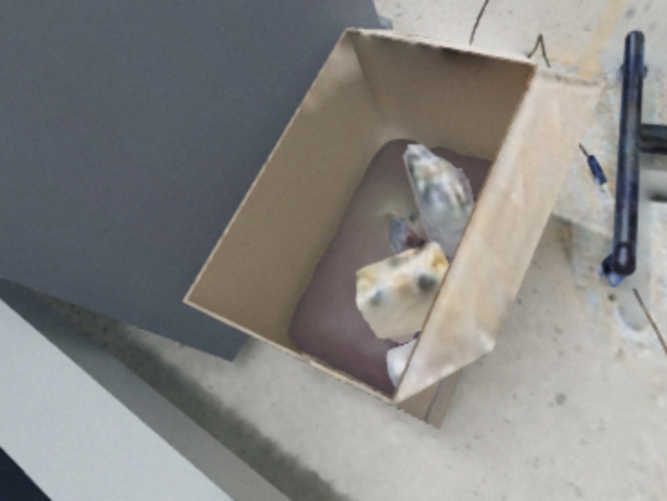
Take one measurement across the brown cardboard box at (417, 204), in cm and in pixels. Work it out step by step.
Actual size ~ 35.8 cm
Endpoints: (281, 136), (529, 261)
Size in pixels = sqrt((529 - 281)**2 + (261 - 136)**2) = 278 px
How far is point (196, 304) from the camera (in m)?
0.605
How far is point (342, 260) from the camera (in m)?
0.810
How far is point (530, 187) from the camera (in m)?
0.575
